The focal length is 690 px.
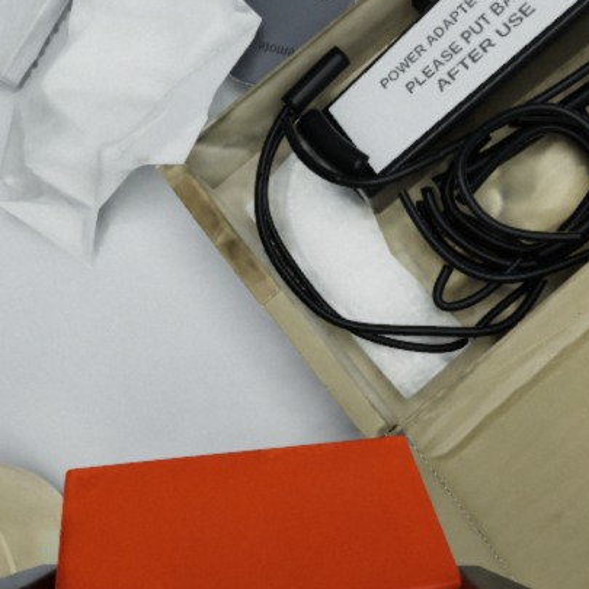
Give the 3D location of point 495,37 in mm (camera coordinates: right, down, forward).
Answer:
(71, -92, 238)

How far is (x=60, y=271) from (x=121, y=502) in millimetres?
209

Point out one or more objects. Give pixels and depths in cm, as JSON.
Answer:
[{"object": "white crumpled tissue", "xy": [90, 103], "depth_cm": 29.3}, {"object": "power adapter", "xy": [460, 61], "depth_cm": 24.1}]

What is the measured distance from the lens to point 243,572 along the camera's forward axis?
0.105 m

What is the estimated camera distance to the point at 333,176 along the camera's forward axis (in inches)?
9.55

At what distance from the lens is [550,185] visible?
0.262 m

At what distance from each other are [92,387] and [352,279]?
0.384 ft

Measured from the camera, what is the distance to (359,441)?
12.7 centimetres

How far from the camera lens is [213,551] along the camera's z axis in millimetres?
107

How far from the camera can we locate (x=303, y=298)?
251 mm

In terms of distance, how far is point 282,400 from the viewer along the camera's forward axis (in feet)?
0.900

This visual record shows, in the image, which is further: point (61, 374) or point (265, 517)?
point (61, 374)

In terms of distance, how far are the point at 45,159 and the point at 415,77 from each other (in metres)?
0.150

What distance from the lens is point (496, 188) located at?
0.873 ft

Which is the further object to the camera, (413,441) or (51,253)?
(51,253)

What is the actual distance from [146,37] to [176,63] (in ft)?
0.068

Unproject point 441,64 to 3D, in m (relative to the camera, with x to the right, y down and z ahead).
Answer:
(0.053, -0.084, 0.244)
